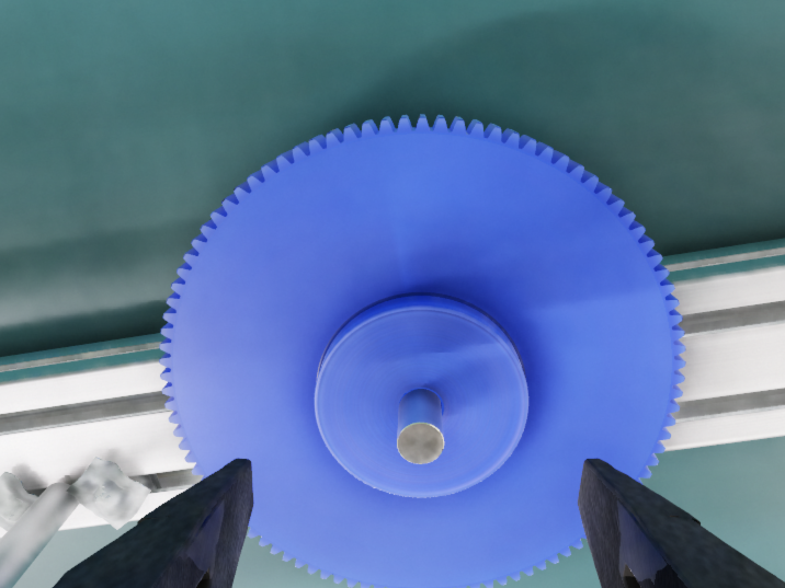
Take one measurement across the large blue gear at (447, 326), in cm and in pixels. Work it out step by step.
Physical size ≈ 15.0 cm
Edge pixels: (247, 533), (594, 175)
Size in pixels = √((594 − 247)² + (533 − 175)²) = 499 px
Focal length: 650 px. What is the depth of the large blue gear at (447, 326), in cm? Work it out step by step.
Depth = focal length × physical size ÷ size in pixels = 650 × 15.0 ÷ 499 = 19.5 cm
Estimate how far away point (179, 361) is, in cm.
18.9
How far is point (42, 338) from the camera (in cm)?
24.2
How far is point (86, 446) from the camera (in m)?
0.224
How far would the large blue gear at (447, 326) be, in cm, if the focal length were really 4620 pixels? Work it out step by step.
Depth = focal length × physical size ÷ size in pixels = 4620 × 15.0 ÷ 499 = 138.9 cm
